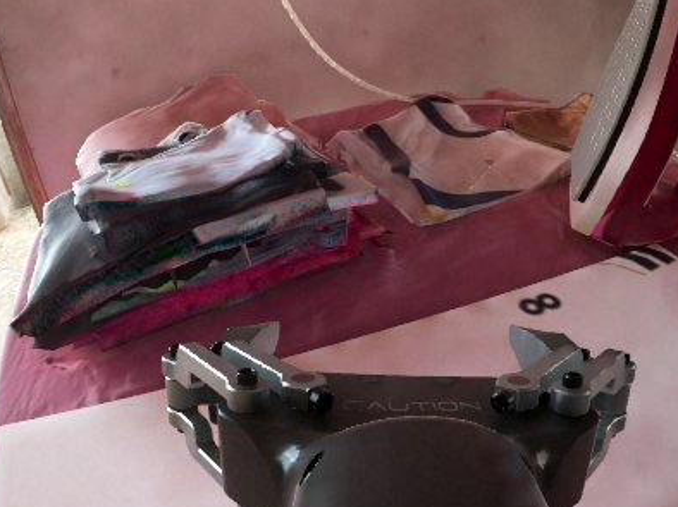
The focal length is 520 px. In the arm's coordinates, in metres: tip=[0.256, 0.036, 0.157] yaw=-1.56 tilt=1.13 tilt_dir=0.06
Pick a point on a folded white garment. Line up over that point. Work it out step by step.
Folded white garment: pixel (255, 155)
Where the gripper would land: (400, 406)
Gap right in the image ≈ -0.097 m
Gap up in the image ≈ 0.170 m
Image right, in the arm's axes = (cos(yaw), sin(yaw)) = (cos(-1.56), sin(-1.56)) = (0.011, -1.000)
Image up, in the arm's axes = (-sin(yaw), cos(yaw)) = (1.000, 0.011)
Move = gap right × image right + gap up × image up = -0.097 × (0.011, -1.000) + 0.170 × (1.000, 0.011) = (0.169, 0.099) m
Target = tip + move = (0.256, 0.036) + (0.169, 0.099) = (0.425, 0.135) m
Length of the move = √(0.169² + 0.099²) = 0.196 m
Already lined up (within 0.02 m)? 0.196 ≥ 0.02, so no
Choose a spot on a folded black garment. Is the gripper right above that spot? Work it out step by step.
Folded black garment: pixel (133, 219)
Where the gripper would land: (400, 406)
Gap right in the image ≈ -0.156 m
Gap up in the image ≈ 0.079 m
Image right, in the arm's axes = (cos(yaw), sin(yaw)) = (cos(-1.56), sin(-1.56)) = (0.011, -1.000)
Image up, in the arm's axes = (-sin(yaw), cos(yaw)) = (1.000, 0.011)
Move = gap right × image right + gap up × image up = -0.156 × (0.011, -1.000) + 0.079 × (1.000, 0.011) = (0.077, 0.157) m
Target = tip + move = (0.256, 0.036) + (0.077, 0.157) = (0.333, 0.193) m
Length of the move = √(0.077² + 0.157²) = 0.175 m
Lined up (within 0.02 m)? 0.175 ≥ 0.02, so no
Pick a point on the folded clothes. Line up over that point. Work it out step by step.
Folded clothes: pixel (80, 272)
Where the gripper would land: (400, 406)
Gap right in the image ≈ -0.196 m
Gap up in the image ≈ 0.058 m
Image right, in the arm's axes = (cos(yaw), sin(yaw)) = (cos(-1.56), sin(-1.56)) = (0.011, -1.000)
Image up, in the arm's axes = (-sin(yaw), cos(yaw)) = (1.000, 0.011)
Move = gap right × image right + gap up × image up = -0.196 × (0.011, -1.000) + 0.058 × (1.000, 0.011) = (0.056, 0.197) m
Target = tip + move = (0.256, 0.036) + (0.056, 0.197) = (0.312, 0.233) m
Length of the move = √(0.056² + 0.197²) = 0.205 m
Already lined up (within 0.02 m)? 0.205 ≥ 0.02, so no
